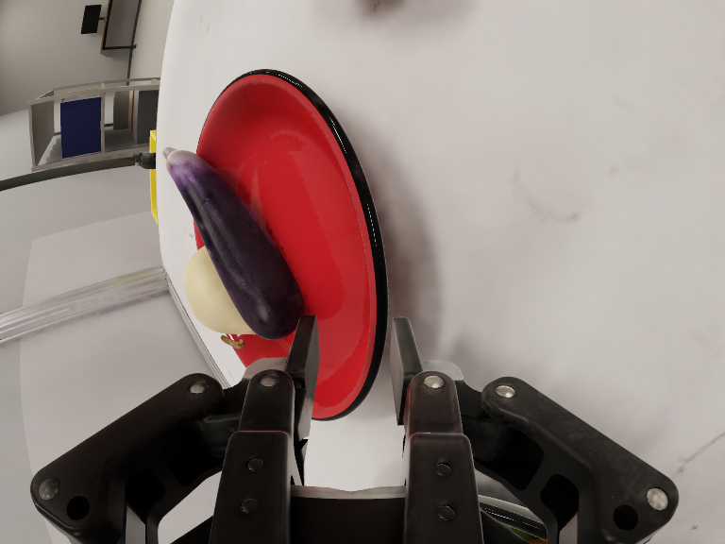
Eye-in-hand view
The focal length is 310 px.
Can you measure the spot at column 353, row 128 to the spot at column 507, row 399? Answer in metres. Format: JSON
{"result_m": 0.147}
Can you measure the spot at column 188, row 19 to the purple eggplant @ column 224, row 237? Answer in metres. Format: JSON
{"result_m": 0.394}
Can you measure the spot at column 18, row 352 to the spot at column 335, row 439? Answer in metres. Format: JSON
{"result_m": 0.939}
